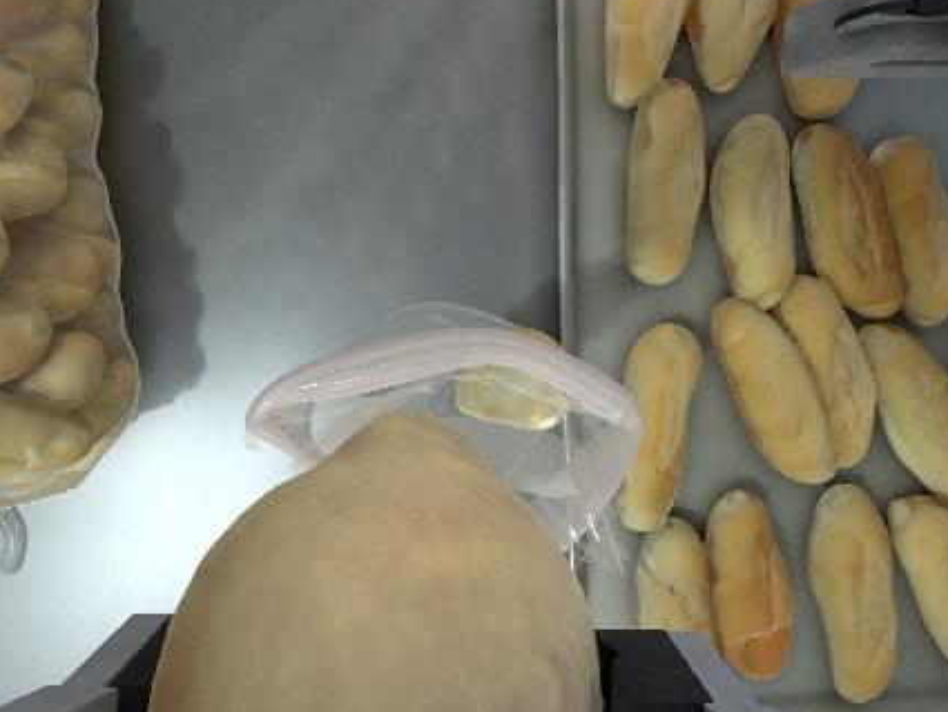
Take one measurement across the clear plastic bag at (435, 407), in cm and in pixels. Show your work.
Real size ≈ 14.6 cm
Endpoints: (303, 365), (628, 470)
Apparent size = √((628 − 303)² + (470 − 365)²) = 342 px
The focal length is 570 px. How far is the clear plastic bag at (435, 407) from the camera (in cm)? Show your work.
Distance from the camera = focal length × real size ÷ apparent size = 570 × 14.6 ÷ 342 = 24.3 cm
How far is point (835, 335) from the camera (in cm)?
42.4
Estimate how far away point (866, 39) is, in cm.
27.9
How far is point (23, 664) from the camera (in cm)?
43.1
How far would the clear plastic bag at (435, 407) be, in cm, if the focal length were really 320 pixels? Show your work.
Distance from the camera = focal length × real size ÷ apparent size = 320 × 14.6 ÷ 342 = 13.7 cm
